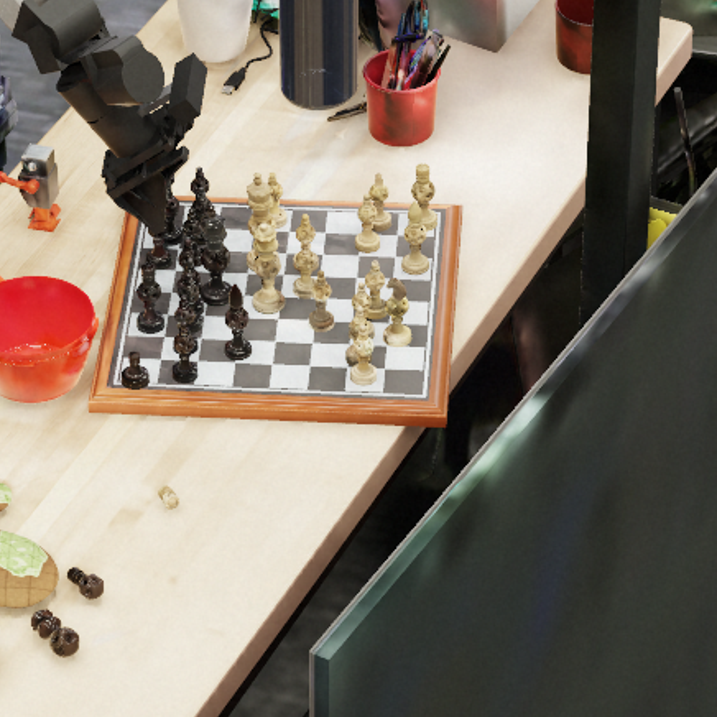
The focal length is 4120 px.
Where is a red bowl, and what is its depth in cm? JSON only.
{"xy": [32, 328], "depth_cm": 444.4}
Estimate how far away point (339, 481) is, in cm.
425.0
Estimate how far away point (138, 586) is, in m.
4.13
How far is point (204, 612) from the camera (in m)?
4.10
